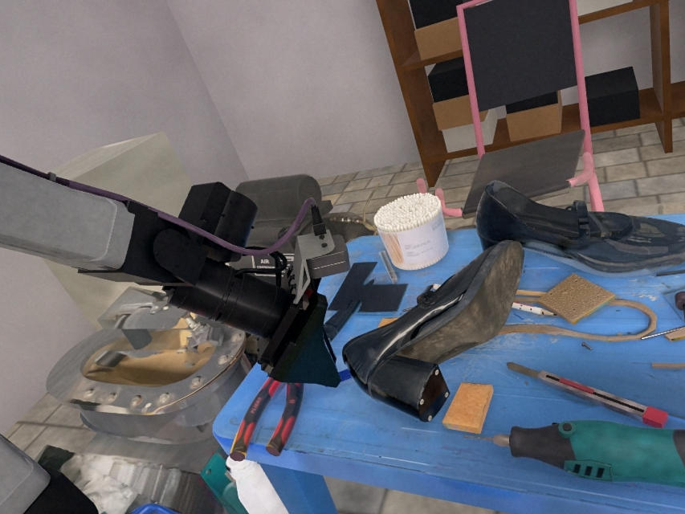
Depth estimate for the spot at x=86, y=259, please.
roughly 39.5 cm
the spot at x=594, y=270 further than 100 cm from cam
no
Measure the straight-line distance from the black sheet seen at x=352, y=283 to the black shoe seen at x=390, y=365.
roughly 27.2 cm
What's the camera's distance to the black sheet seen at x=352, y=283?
roughly 77.3 cm
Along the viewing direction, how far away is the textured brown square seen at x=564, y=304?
roughly 56.9 cm
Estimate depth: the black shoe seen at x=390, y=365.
roughly 51.2 cm
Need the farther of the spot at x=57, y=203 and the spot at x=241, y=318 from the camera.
the spot at x=241, y=318
